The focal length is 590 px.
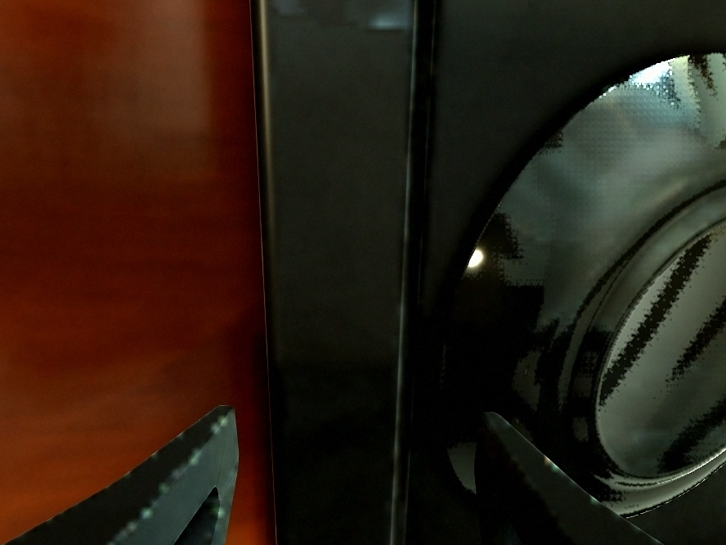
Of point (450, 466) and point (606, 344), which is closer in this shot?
point (606, 344)

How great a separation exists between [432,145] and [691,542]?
0.702 ft

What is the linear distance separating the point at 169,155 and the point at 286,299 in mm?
36

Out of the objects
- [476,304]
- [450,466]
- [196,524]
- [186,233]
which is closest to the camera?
[196,524]

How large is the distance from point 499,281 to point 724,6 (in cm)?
9.2

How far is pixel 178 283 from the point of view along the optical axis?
12.3cm

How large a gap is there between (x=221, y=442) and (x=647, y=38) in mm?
133

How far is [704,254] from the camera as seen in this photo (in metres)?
0.15

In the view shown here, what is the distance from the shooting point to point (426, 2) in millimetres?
106

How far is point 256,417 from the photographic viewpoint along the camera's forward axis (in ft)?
0.46

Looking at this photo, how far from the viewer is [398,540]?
153 millimetres

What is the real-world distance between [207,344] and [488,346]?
66 mm

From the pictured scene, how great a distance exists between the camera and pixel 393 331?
11.5 centimetres

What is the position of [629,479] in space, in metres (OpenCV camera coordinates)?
(0.077, 0.059, 0.169)

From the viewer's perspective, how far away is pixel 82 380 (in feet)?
0.40

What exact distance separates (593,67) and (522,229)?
4.2 centimetres

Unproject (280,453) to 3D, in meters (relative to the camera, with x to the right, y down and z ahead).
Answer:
(-0.016, 0.036, 0.117)

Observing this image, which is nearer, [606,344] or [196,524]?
[196,524]

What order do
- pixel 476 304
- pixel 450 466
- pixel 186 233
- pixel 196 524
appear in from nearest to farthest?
pixel 196 524 → pixel 186 233 → pixel 476 304 → pixel 450 466

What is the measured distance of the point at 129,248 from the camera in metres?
0.12

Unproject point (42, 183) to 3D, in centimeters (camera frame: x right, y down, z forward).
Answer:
(-5.7, -1.6, 10.6)

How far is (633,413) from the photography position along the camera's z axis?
0.525 feet

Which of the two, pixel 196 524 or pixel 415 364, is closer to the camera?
pixel 196 524
